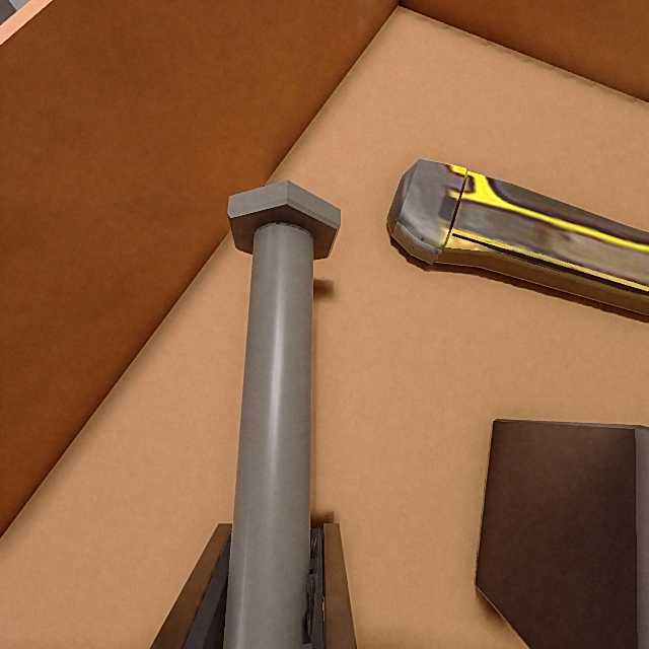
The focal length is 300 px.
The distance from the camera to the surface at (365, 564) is 96 millimetres.
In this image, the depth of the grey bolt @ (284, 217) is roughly 77 millimetres.
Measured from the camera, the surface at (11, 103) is 52 millimetres away.
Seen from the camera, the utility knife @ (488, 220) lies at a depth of 110 millimetres.
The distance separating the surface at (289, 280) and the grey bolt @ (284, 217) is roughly 16 millimetres.
